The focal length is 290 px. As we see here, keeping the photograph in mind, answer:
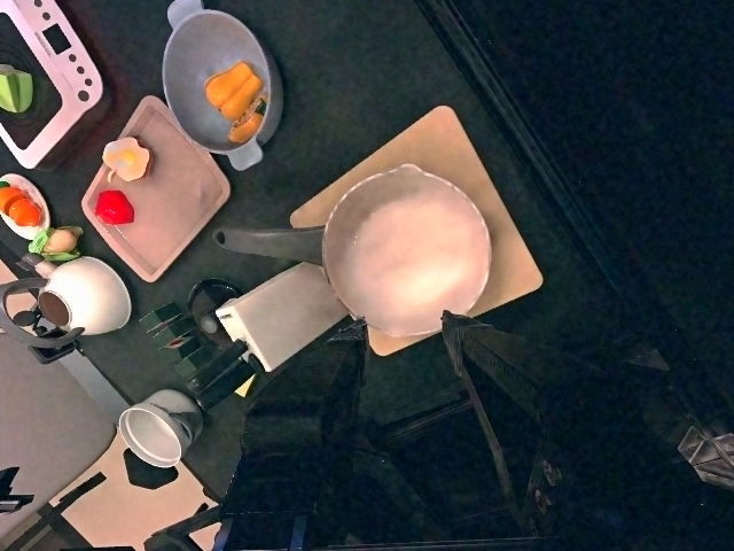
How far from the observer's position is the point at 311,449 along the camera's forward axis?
0.066 m

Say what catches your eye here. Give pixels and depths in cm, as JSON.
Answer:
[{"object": "frying pan", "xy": [430, 265], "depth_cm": 22.5}, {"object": "dark green block", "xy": [170, 311], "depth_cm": 43.3}, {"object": "kettle", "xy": [99, 303], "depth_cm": 41.7}]

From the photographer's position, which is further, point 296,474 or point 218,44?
point 218,44

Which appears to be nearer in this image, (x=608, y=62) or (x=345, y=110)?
(x=608, y=62)

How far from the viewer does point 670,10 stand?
4.27 inches

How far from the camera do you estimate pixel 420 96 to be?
294 mm

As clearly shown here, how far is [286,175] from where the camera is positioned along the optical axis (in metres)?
0.349

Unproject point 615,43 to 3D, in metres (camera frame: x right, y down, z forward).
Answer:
(0.118, -0.110, 0.139)

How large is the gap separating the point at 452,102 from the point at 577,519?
12.68 inches

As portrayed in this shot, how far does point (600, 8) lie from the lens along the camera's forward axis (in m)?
0.134

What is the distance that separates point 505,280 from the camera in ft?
0.725

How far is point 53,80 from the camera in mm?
343

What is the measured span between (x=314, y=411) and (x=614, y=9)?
0.201 metres

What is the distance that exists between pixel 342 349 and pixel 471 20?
0.328m

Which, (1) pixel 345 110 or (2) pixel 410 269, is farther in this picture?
(1) pixel 345 110

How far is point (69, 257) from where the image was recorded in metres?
0.428

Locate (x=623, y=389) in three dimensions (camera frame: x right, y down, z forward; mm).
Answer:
(56, 25, 64)

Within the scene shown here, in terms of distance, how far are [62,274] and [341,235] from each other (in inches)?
17.50
